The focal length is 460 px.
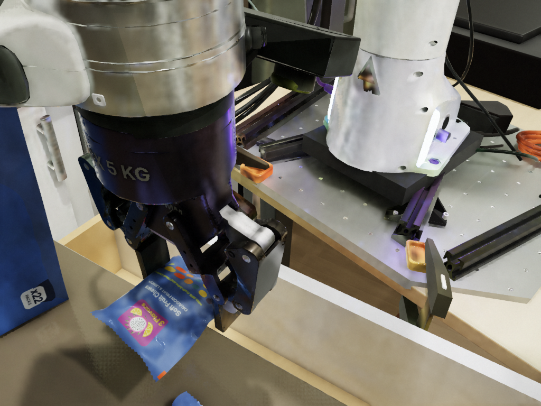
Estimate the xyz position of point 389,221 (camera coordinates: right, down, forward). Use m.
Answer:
(0.150, 0.023, 0.582)

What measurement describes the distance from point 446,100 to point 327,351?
33.8 centimetres

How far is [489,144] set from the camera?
74.5 centimetres

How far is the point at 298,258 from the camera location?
1764 millimetres

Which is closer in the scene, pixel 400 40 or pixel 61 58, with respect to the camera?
pixel 61 58

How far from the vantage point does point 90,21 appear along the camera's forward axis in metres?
0.158

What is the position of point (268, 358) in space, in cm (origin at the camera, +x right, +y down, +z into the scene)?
(-0.2, 19.3, 57.3)

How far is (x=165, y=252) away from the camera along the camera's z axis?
338 millimetres

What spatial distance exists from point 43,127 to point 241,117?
56.7 cm

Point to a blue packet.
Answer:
(150, 316)

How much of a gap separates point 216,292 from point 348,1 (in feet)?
5.422

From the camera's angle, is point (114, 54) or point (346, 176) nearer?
point (114, 54)

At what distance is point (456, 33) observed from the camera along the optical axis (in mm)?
934

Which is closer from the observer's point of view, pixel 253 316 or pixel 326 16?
pixel 253 316

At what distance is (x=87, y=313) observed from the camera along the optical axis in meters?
0.399

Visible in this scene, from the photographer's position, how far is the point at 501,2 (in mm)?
1071

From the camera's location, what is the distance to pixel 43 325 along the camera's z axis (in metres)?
0.387

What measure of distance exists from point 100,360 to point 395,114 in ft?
1.333
